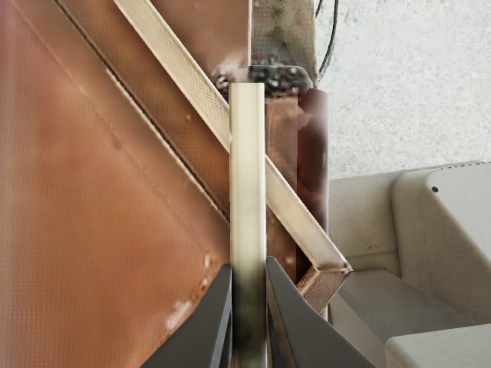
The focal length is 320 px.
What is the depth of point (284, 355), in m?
0.068
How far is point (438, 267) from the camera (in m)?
0.519
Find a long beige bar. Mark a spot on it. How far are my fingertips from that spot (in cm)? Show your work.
Where the fingertips would meet: at (248, 273), depth ≈ 11.3 cm
Long beige bar: at (250, 317), depth ≈ 10.5 cm
Ahead = object depth − fingertip depth = 10.5 − 11.3 = -0.8 cm
Right of the fingertips ≈ 0.0 cm
Down from the fingertips ≈ 1.2 cm
Distance = √(ahead² + right² + down²) = √((-0.8)² + 0.0² + 1.2²) = 1.4 cm
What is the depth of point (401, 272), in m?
0.638
